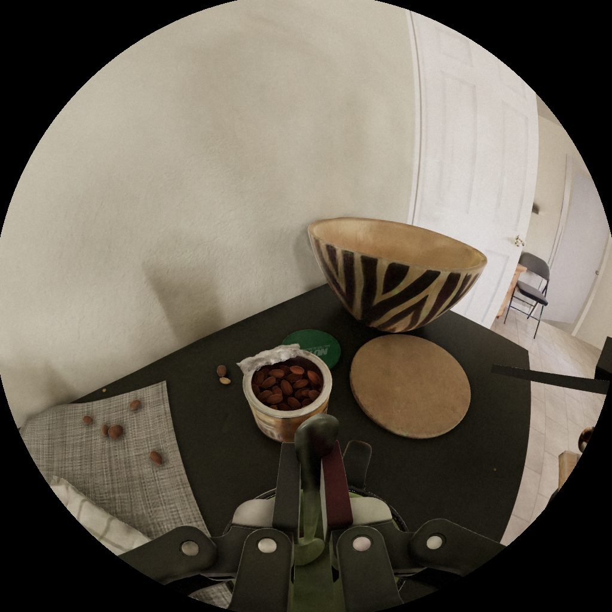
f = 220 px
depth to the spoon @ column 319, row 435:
6.0 centimeters.
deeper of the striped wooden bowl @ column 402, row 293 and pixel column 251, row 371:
The striped wooden bowl @ column 402, row 293.
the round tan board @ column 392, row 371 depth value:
26.9 centimeters.
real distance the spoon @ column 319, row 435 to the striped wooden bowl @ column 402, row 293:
21.4 centimeters.
